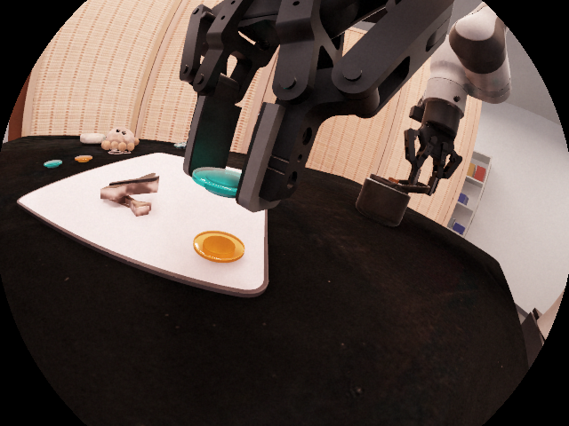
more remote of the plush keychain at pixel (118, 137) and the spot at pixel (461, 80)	the plush keychain at pixel (118, 137)
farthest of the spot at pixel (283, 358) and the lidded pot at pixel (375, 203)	the lidded pot at pixel (375, 203)
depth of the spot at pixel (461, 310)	11.5 cm
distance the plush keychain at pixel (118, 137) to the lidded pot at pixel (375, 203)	49.1 cm
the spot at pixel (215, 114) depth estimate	7.7 cm
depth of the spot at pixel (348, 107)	5.4 cm
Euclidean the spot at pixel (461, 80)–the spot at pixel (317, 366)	45.3 cm
